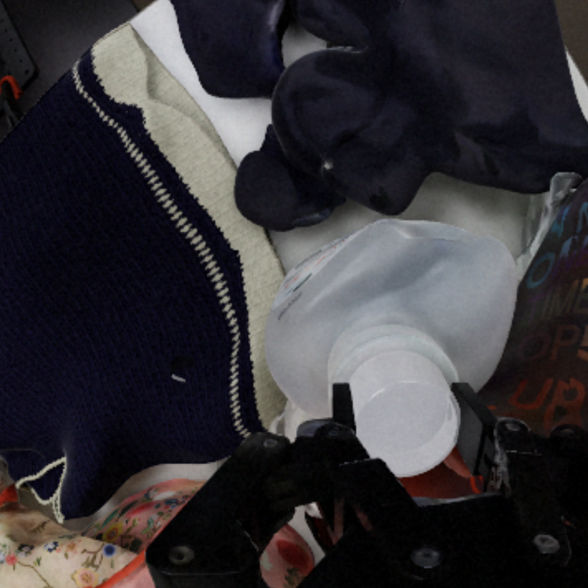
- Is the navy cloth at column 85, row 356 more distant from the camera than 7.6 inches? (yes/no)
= Yes.
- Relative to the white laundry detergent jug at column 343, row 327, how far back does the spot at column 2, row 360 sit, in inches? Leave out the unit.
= 8.2
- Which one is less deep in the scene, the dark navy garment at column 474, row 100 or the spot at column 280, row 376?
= spot at column 280, row 376
